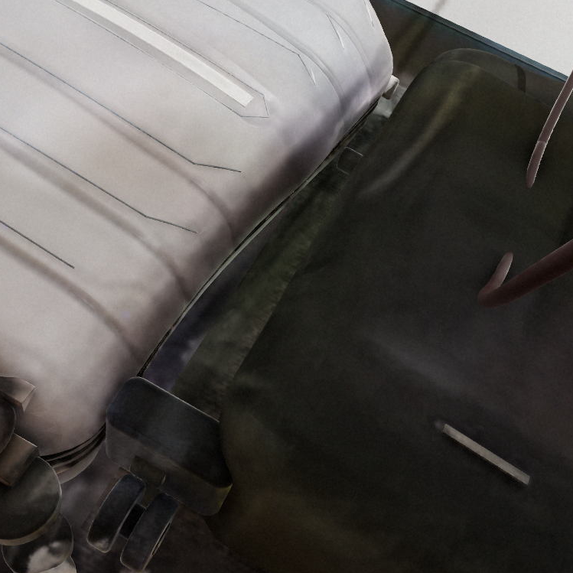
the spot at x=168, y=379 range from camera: 23.6 inches
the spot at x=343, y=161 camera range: 29.5 inches
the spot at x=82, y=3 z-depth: 19.7 inches
